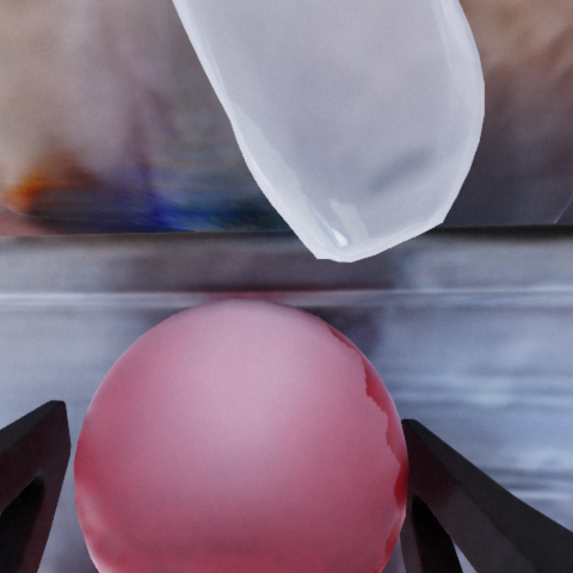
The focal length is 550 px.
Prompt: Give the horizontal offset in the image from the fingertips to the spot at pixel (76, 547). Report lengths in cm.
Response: 4.8 cm left

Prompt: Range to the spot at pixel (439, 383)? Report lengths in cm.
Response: ~12.5 cm

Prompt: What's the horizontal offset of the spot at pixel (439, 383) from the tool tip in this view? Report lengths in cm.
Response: 4.7 cm right

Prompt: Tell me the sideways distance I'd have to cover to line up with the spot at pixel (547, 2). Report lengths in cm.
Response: 6.8 cm right

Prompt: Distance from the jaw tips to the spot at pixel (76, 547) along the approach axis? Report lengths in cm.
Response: ~1.9 cm

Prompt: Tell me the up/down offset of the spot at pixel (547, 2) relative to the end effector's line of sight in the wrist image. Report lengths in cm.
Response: 8.0 cm up

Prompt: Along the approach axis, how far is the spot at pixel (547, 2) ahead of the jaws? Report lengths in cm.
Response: ~4.5 cm

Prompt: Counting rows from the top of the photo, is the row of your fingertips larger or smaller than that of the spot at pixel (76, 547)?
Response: Smaller

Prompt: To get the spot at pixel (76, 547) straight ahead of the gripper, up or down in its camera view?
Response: Down

